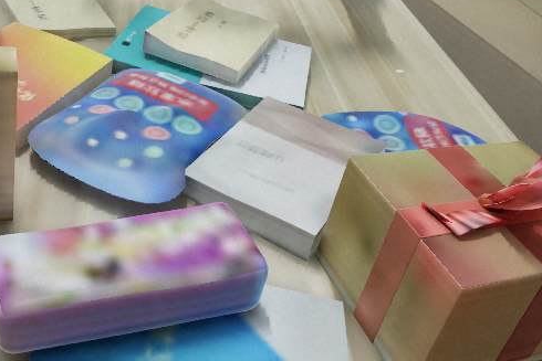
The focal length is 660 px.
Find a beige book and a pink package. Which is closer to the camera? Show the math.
Beige book: pixel (207, 46), depth: about 88.9 cm
Pink package: pixel (37, 271), depth: about 49.3 cm
Depths: 49.3 < 88.9
Answer: pink package
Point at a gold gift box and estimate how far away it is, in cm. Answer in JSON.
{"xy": [471, 280], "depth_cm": 46.6}
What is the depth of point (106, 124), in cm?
71.0
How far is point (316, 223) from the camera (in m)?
0.627
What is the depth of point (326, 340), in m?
0.542
